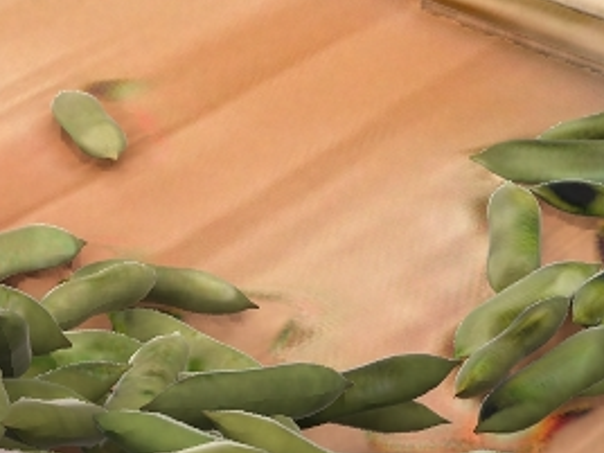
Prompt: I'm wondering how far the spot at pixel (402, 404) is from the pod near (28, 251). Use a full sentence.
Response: The 3D distance between the pod near (28, 251) and the spot at pixel (402, 404) comes to 10.8 cm.

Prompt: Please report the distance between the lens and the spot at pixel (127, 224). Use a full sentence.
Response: The camera is separated from the spot at pixel (127, 224) by 61.9 cm.

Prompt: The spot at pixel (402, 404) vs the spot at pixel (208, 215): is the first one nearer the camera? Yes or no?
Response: yes

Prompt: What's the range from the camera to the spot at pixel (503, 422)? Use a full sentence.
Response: The spot at pixel (503, 422) appears at a camera distance of 55.1 cm.

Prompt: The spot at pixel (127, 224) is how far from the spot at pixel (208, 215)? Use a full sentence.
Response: Measured in 3D, the distance from the spot at pixel (208, 215) to the spot at pixel (127, 224) is 2.0 cm.

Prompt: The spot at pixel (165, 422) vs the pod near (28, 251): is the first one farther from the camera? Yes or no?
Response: no

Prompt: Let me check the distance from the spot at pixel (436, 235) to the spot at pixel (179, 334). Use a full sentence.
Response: Measured point to point, the spot at pixel (436, 235) and the spot at pixel (179, 334) are 9.4 cm apart.

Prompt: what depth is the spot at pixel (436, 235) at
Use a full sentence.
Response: Looking through the camera, the spot at pixel (436, 235) is about 62.4 cm away.

